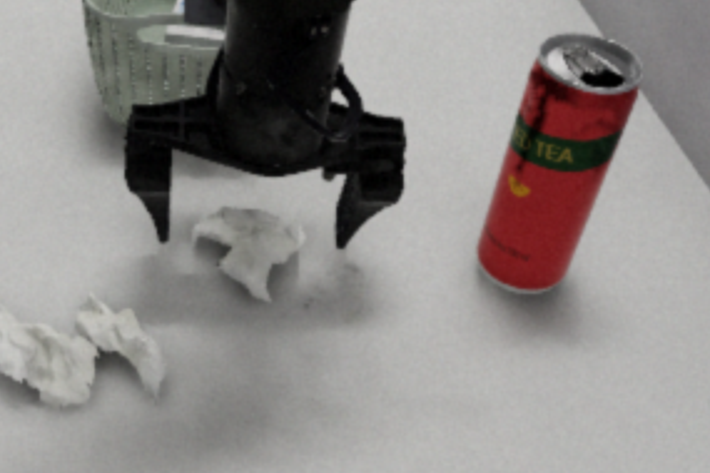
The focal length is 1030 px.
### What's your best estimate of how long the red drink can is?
~6.0 inches

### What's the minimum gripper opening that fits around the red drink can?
~2.1 inches

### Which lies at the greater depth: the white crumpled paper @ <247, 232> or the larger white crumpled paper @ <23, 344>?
The white crumpled paper

